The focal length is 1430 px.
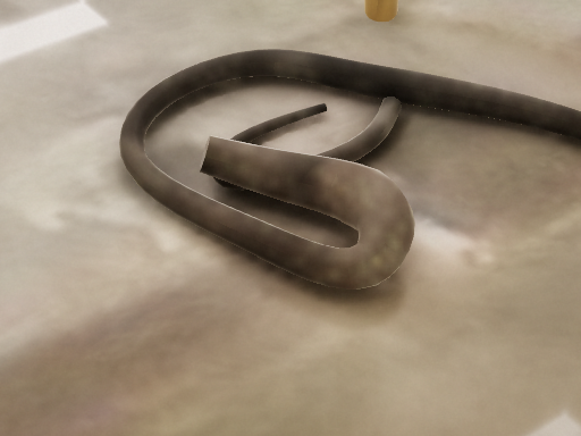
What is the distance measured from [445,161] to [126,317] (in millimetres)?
247

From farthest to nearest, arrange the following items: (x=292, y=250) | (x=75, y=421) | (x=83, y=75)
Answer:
(x=83, y=75), (x=292, y=250), (x=75, y=421)

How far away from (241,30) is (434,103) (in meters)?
0.174

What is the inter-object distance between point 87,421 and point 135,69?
34.0 centimetres

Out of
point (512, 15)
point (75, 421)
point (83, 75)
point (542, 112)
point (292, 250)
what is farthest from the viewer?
point (512, 15)

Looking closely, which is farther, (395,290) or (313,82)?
(313,82)

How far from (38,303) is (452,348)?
23.9 cm

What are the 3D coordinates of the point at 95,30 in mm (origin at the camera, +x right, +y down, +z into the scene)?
(-144, -139, 1058)

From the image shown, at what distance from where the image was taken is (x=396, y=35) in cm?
105.5

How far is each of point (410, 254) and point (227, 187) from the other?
128mm

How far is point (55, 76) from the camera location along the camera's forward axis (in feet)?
3.309

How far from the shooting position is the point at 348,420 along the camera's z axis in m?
0.753

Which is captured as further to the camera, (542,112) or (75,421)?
(542,112)

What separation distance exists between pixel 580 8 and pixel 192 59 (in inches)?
11.89

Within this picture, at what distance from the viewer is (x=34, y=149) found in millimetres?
940

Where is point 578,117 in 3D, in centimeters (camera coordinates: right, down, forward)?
(19.0, -6.6, 94.3)

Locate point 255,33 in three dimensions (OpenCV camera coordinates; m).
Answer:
(-0.026, -0.137, 1.056)

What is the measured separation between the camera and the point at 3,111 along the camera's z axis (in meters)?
0.974

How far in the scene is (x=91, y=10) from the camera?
108.0 centimetres

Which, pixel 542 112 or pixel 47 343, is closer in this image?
pixel 47 343

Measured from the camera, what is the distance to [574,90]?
1.001 metres

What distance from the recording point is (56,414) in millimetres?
754

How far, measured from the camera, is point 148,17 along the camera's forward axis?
107.3 centimetres
